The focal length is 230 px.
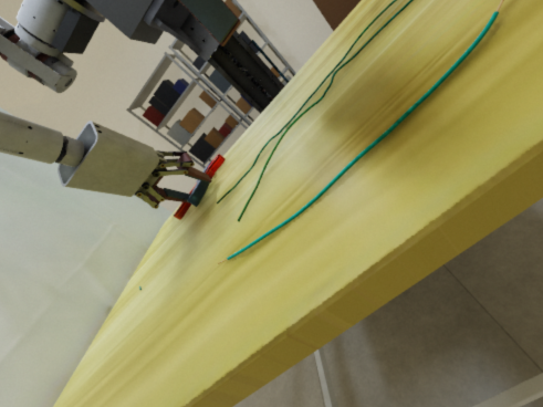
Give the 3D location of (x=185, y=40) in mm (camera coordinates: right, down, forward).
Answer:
(-240, -472, 711)

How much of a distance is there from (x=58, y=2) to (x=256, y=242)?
82.9cm

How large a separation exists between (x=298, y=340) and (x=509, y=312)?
0.783 m

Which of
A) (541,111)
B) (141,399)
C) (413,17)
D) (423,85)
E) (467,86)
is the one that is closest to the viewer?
(541,111)

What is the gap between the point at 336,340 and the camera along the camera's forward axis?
0.865 metres

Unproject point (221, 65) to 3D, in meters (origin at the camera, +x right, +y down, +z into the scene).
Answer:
(-0.171, -0.505, 0.885)

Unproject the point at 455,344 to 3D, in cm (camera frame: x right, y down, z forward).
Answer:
(51.4, 39.2, 58.0)

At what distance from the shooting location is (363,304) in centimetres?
8.8

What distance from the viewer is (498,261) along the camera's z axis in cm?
60.9

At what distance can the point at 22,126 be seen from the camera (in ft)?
0.874

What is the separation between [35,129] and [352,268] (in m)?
0.350

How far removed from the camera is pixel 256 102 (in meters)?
0.923

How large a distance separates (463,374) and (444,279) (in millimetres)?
259

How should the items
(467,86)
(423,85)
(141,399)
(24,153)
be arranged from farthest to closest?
(24,153) > (141,399) > (423,85) > (467,86)

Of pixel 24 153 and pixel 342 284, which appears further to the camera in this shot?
pixel 24 153

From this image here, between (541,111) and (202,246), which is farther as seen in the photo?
(202,246)

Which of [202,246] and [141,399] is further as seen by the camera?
[202,246]

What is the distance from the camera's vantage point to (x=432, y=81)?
0.122 metres

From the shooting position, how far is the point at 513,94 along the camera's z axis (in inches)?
3.09

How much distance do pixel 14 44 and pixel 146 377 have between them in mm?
869

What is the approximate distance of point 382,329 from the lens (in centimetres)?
75.6

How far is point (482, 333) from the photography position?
0.549 metres

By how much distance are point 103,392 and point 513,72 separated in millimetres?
369
